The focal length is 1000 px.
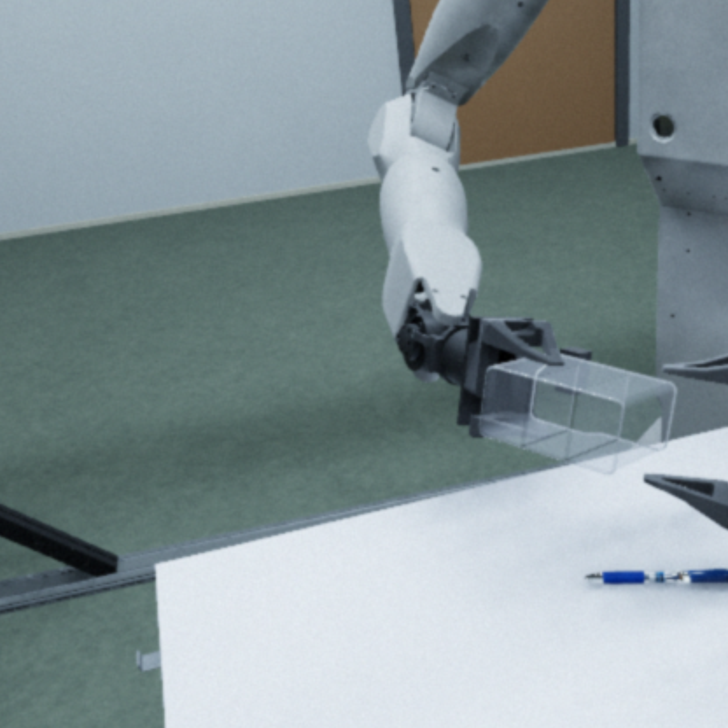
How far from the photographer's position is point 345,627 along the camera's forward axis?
909 mm

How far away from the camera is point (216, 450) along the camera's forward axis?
2.48 m

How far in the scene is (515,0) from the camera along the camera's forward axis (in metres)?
1.19

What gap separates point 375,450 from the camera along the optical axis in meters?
2.38

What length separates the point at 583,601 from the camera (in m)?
0.89

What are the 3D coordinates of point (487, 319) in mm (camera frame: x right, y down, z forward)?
(113, -39, 886)

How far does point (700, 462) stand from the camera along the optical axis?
41.56 inches

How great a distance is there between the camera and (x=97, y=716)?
1760mm

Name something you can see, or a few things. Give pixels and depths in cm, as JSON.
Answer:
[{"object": "clear pen holder", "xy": [566, 403], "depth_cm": 76.8}]

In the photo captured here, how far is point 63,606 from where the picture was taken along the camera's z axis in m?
2.03
